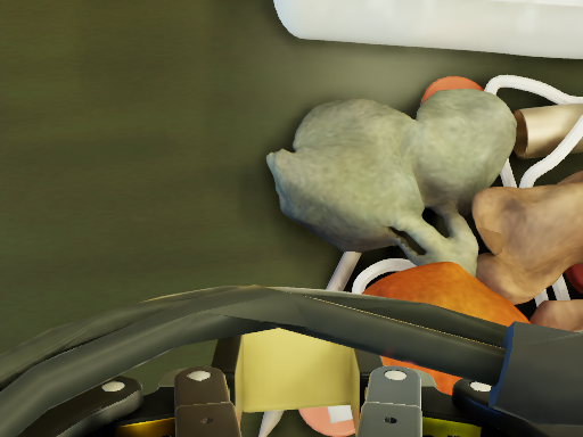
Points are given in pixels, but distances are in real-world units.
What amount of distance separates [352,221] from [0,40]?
23.9 cm

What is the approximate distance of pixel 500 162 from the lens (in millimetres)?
354

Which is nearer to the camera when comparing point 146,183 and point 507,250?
point 507,250

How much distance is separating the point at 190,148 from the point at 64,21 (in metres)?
0.114

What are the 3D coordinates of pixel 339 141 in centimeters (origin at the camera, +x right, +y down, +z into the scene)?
(2.4, -3.9, 34.3)

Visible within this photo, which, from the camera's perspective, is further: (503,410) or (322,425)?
(322,425)

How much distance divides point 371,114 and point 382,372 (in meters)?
0.209

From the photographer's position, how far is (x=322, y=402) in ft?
0.637

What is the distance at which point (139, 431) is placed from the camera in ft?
0.495

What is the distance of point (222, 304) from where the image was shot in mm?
86

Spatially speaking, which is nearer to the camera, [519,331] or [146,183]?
[519,331]

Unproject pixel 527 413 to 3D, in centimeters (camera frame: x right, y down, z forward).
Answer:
(2.7, 2.2, 7.7)

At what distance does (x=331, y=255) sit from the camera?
14.13 inches

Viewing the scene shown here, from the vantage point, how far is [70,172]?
1.233 ft

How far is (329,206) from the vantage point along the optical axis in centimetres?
32.7

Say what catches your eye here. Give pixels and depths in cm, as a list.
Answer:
- white cord [500,81]: 36.3 cm

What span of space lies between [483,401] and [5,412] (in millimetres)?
104

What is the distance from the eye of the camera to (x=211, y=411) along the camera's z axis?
0.133m
